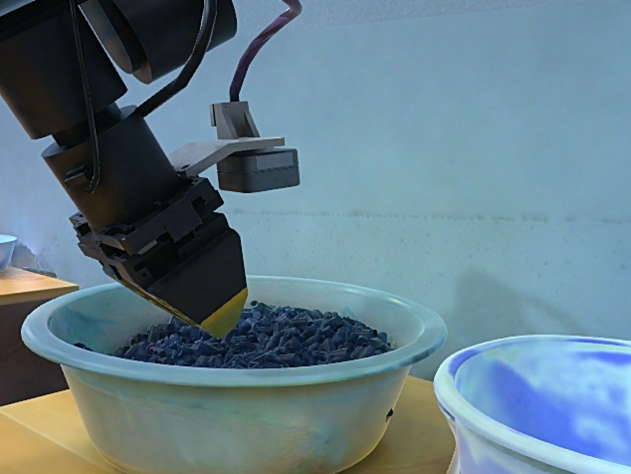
How far does the spot at (336, 71) lie from the point of view of this shot? Report lengths in cm. Tell me briefly.

Roughly 66.8 centimetres.

Depth to the spot at (436, 368), please. Report lengths in cm. Tell me briefly.

The spot at (436, 368) sits about 61.1 centimetres away.

At what distance from the camera does the pale teal basin at pixel (169, 420) appear? Report lengths in cm. Tell me briefly.

I'd say 37.6 centimetres.

Could you estimate how far the spot at (336, 411) is from the camera? Report lengths in cm. Tell me briefly.

Close to 39.1 centimetres.

distance from the pale teal basin at pixel (169, 420) to the spot at (42, 169)? Report lengths in cm. Tell me briefly.

Close to 78.6 centimetres.

Of the two, the spot at (195, 215) and the spot at (50, 234), which one is farther back? Tell me briefly.

My answer is the spot at (50, 234).

